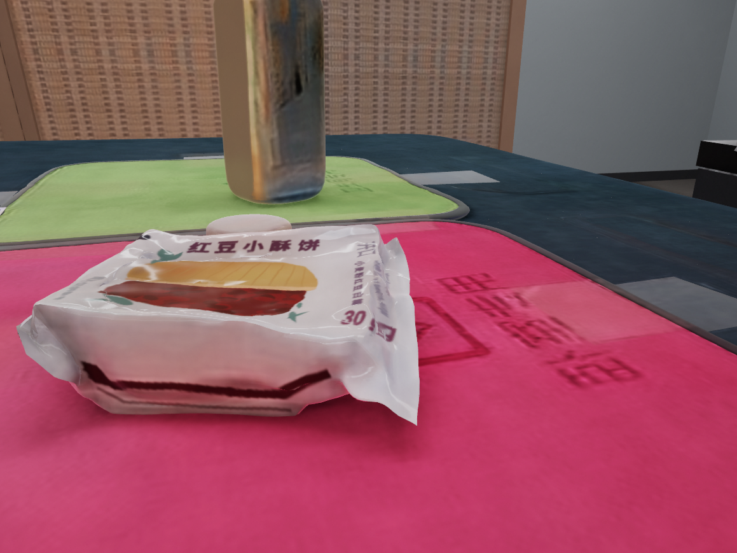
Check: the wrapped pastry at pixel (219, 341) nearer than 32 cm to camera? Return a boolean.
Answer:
True
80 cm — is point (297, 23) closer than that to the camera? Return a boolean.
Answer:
True
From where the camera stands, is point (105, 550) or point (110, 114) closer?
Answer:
point (105, 550)
